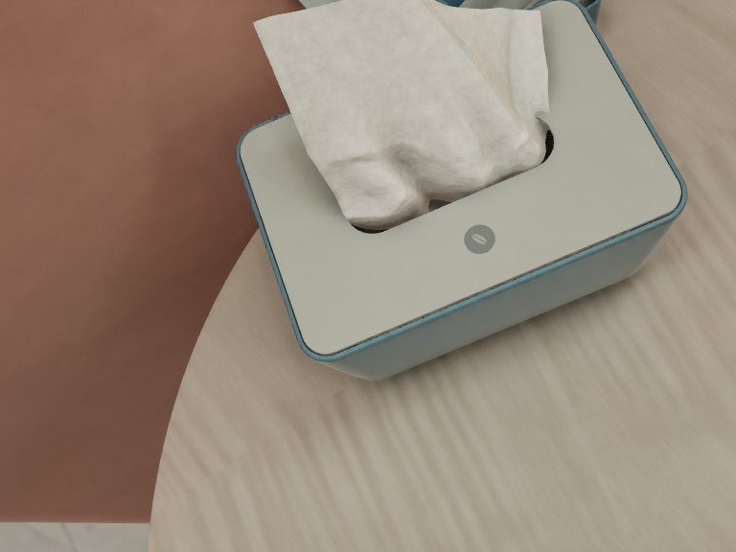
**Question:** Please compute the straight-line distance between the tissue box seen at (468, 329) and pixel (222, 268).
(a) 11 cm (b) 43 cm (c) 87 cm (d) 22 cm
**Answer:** (d) 22 cm

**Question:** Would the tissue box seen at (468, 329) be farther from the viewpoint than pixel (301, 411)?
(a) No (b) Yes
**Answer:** (a) No

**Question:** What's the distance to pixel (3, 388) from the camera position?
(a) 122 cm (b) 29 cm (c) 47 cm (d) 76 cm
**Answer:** (c) 47 cm

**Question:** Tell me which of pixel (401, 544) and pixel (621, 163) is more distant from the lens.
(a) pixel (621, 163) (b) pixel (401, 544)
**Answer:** (b) pixel (401, 544)

